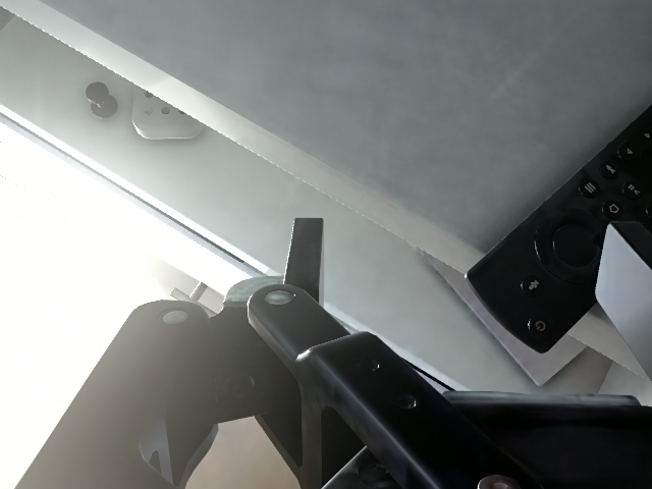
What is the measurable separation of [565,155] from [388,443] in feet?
0.710

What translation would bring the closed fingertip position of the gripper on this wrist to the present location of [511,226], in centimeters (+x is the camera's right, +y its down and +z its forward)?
(3.8, -0.6, 8.6)

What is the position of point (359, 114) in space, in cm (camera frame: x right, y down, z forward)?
(1.4, -5.3, 27.3)

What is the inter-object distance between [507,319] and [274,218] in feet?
0.876

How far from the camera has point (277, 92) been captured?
276 mm

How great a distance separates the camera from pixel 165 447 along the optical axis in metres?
0.102

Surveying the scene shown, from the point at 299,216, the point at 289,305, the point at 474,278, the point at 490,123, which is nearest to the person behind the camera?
the point at 289,305

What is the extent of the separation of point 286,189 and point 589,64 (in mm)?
244

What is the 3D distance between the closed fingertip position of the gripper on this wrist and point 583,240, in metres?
0.089

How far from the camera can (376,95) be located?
0.908 ft

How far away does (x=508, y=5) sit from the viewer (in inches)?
11.63

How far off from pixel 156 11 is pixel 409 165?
129 millimetres

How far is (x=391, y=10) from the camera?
0.292 metres

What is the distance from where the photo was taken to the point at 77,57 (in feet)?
1.687

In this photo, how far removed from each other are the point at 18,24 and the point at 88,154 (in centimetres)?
13.2

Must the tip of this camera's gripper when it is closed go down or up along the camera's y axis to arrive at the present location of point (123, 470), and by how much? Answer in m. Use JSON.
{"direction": "down", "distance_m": 0.029}

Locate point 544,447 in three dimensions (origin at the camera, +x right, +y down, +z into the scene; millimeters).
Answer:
(30, 27, 90)

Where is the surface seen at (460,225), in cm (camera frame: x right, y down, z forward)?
(5.2, -0.7, 25.7)

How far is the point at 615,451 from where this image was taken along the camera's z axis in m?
0.089

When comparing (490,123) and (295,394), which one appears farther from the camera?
(490,123)

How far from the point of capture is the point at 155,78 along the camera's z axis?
0.291 m

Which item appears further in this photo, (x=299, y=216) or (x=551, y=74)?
(x=299, y=216)

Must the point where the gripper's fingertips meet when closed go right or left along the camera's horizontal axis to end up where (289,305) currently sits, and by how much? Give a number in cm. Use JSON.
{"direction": "left", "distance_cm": 4.1}

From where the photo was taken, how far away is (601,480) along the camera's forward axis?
0.278 ft

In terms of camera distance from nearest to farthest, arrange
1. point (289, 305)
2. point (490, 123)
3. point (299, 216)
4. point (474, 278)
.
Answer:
point (289, 305)
point (474, 278)
point (490, 123)
point (299, 216)

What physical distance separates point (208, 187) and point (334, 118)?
225 millimetres

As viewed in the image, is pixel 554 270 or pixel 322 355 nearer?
pixel 322 355
